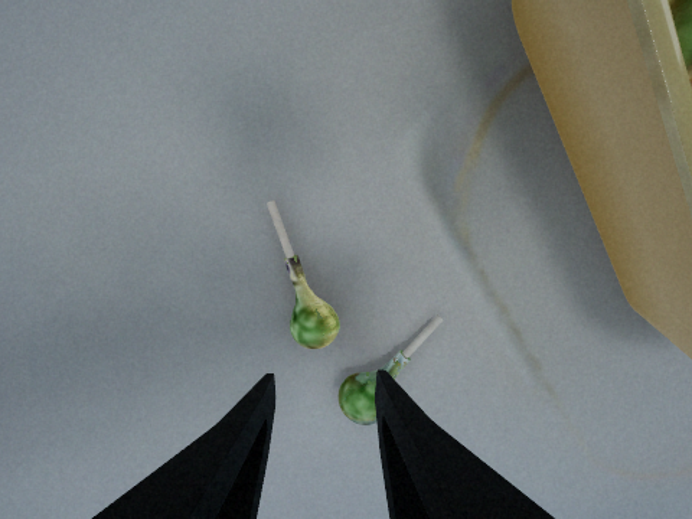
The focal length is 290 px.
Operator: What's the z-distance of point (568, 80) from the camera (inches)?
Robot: ~4.1 inches.
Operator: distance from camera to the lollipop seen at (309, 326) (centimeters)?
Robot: ~14.6 centimeters.
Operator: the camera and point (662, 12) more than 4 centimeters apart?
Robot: Yes.
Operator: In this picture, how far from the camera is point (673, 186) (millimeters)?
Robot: ~86 millimeters.
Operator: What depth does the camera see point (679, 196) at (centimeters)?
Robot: ~8.6 centimeters.
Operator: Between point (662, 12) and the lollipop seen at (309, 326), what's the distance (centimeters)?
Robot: ~14.5 centimeters.
